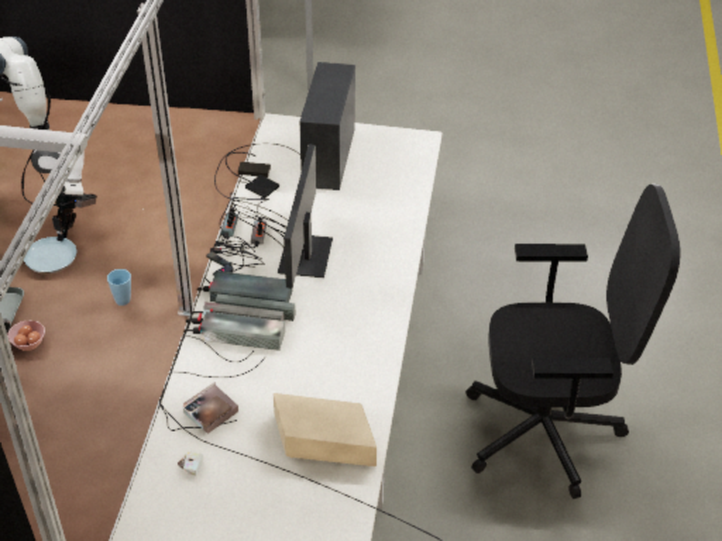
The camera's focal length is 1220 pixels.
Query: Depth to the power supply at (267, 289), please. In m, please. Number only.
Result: 4.19
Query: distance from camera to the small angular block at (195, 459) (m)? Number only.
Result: 3.68
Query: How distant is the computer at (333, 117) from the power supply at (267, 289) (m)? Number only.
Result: 0.74
